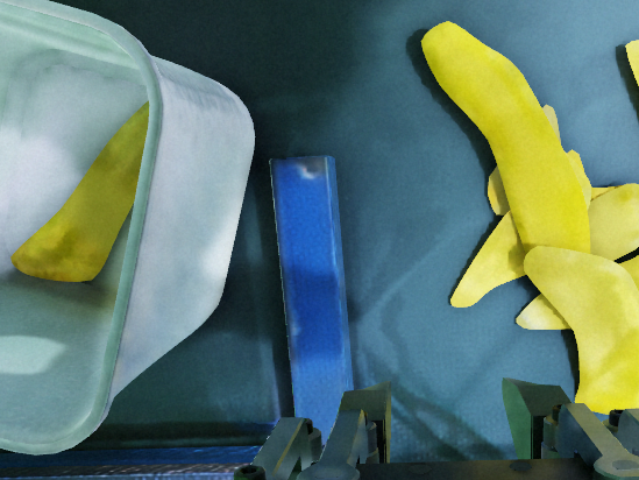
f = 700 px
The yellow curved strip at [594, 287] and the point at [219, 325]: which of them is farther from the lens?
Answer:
the point at [219, 325]
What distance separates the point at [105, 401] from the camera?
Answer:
21.8 cm
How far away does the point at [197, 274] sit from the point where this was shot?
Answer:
29.4 cm
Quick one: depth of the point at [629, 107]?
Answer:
31.4 cm
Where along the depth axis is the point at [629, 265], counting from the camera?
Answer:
31.1 cm
